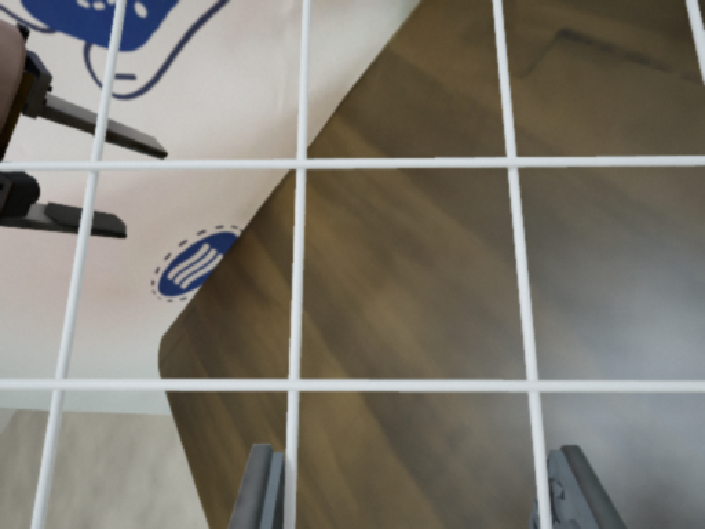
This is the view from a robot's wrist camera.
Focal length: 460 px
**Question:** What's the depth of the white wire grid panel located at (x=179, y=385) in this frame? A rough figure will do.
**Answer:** Depth: 9 cm.

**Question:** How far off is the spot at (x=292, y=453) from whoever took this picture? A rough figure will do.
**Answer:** Somewhere near 9 cm.

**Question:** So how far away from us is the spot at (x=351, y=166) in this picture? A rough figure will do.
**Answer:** Around 11 cm.

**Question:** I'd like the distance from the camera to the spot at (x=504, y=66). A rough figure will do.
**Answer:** Roughly 11 cm from the viewpoint.

